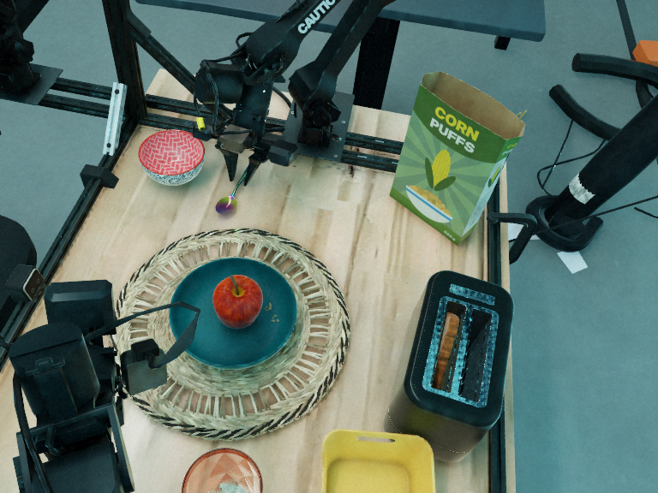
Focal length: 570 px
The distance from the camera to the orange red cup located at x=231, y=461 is 67.6 centimeters.
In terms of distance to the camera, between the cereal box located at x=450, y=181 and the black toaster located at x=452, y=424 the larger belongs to the cereal box.
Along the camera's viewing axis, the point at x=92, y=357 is 57.8 centimeters out.
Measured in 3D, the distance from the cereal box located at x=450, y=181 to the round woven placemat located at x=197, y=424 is 56.0 centimeters.
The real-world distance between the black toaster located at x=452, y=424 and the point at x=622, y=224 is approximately 184.9 centimeters.
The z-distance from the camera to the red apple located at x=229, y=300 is 84.1 centimeters.
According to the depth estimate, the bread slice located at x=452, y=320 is 75.4 centimeters from the camera.
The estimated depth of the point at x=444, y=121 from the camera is 91.3 centimeters.
